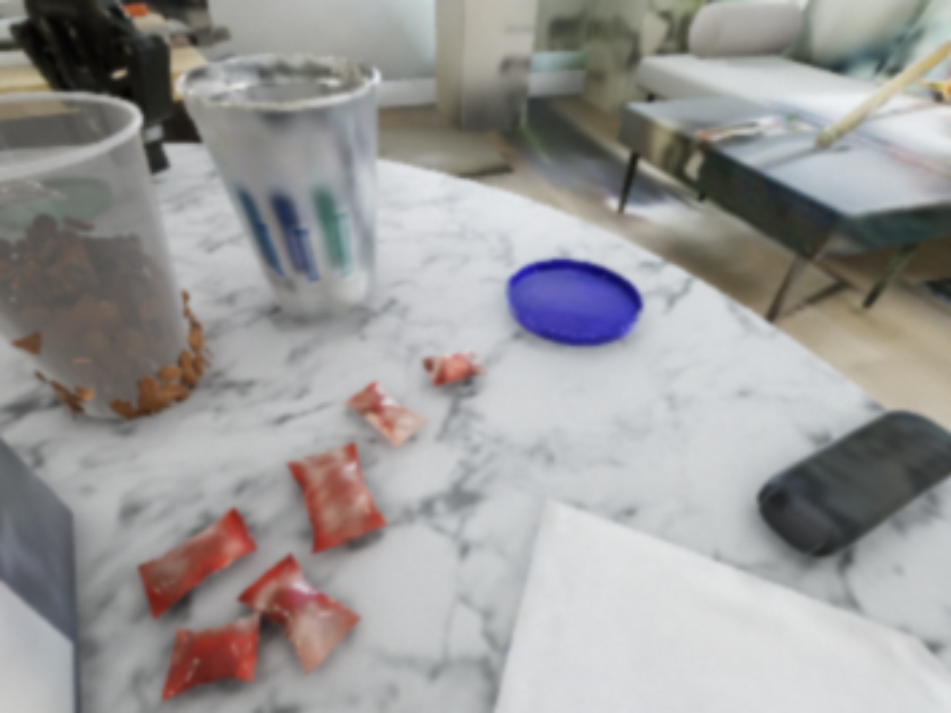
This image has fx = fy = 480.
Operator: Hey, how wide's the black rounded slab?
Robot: About 1.6 inches across.
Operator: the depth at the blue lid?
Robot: The depth is 12.2 inches.
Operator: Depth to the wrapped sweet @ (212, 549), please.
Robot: That's 7.2 inches.
